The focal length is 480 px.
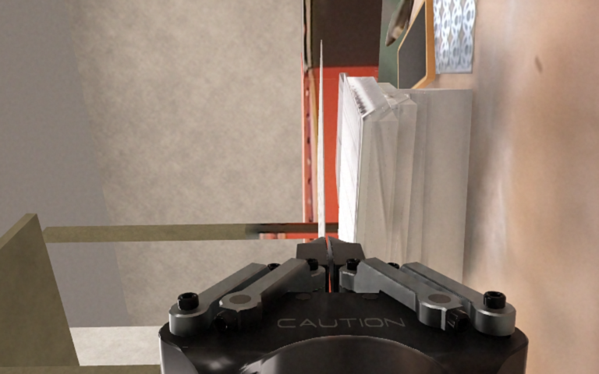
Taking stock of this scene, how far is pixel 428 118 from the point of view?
16.45 inches

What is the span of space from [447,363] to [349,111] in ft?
1.13

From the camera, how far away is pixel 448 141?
1.385 ft

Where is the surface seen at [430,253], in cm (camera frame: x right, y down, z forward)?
(12.2, 6.2, 44.3)

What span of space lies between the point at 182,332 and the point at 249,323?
0.055 feet

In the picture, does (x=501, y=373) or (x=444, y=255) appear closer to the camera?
(x=501, y=373)

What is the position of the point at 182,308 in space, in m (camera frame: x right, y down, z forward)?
(-0.029, 0.030, 0.119)

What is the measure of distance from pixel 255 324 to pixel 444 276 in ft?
0.19

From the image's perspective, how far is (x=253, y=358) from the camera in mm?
105

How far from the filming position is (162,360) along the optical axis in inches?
4.65

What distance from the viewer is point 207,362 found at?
109 mm

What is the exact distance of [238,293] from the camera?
0.424 feet

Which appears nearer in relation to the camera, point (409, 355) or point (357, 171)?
point (409, 355)

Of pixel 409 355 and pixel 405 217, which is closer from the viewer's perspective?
pixel 409 355

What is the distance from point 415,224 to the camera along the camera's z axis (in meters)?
0.43

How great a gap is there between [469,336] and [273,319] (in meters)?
0.05

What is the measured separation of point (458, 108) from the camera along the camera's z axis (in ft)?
1.37
